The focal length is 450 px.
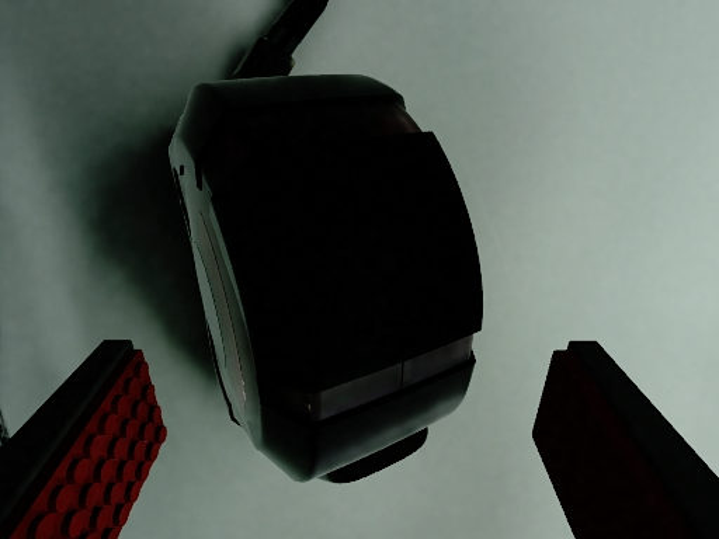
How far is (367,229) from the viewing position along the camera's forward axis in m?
0.065

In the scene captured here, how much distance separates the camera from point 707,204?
0.868ft

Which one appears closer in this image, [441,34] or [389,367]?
[389,367]

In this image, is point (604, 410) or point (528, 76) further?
point (528, 76)

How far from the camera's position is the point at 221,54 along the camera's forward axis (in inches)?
4.91

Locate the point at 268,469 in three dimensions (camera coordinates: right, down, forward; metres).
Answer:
(-0.033, 0.073, 0.163)

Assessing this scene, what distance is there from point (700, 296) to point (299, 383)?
0.317m

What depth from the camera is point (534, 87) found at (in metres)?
0.181

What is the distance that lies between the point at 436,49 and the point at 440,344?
0.123 m

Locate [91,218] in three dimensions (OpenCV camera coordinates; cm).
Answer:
(-7.1, -1.4, 11.9)

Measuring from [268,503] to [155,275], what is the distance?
9.6 cm

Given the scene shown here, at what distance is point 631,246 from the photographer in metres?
0.238

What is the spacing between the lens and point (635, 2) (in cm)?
19.8

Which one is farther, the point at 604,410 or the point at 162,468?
the point at 162,468

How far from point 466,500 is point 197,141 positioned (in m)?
0.215

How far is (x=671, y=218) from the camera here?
250 mm

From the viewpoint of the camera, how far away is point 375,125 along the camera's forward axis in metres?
0.075
